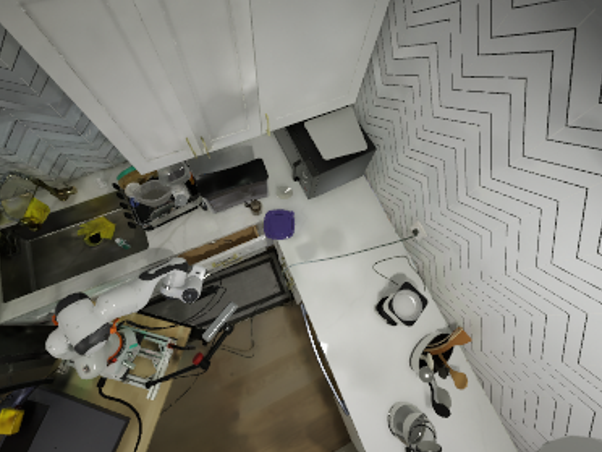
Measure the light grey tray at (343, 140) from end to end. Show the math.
Actual size ~ 25.2 cm
Edge pixels: (314, 143), (358, 127)
Size in pixels = sqrt((358 - 314)**2 + (143 - 127)**2) = 47 px
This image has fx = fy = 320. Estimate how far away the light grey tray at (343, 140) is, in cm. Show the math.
Depth = focal length * actual size / size in pixels = 320 * 25.2 / 47 = 171.6 cm
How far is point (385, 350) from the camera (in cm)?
159.4
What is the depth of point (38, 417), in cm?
147.0
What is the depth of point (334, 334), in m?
1.608
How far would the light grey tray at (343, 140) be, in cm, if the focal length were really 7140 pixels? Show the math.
Depth = focal length * actual size / size in pixels = 7140 * 25.2 / 47 = 3828.3 cm
